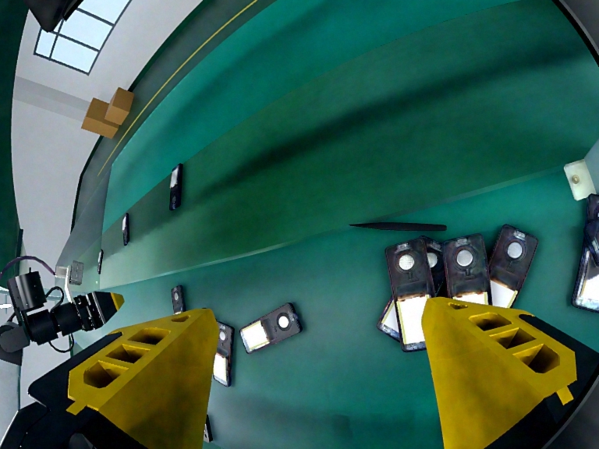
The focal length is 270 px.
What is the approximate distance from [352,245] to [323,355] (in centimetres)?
15.3

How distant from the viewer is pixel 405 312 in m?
0.255

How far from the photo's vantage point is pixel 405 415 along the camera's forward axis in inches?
9.75

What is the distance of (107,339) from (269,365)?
0.365m

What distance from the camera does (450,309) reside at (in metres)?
0.074

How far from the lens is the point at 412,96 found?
12.37 inches

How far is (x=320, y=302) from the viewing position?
0.347 metres

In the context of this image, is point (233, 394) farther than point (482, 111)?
Yes

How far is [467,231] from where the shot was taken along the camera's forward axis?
0.254 metres

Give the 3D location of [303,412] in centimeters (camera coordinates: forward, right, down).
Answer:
(32.7, 0.5, 27.6)

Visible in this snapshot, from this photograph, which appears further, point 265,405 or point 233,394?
point 233,394

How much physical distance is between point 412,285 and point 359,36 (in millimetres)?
413

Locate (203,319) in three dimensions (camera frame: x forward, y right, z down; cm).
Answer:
(8.7, -3.4, 3.3)

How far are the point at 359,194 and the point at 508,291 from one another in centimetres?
21.5

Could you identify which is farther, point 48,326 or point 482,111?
point 48,326

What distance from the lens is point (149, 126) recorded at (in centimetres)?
90.8

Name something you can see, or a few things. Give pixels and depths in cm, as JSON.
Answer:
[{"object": "thin black rod", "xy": [439, 228], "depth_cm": 27.1}]

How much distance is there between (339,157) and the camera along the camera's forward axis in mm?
369
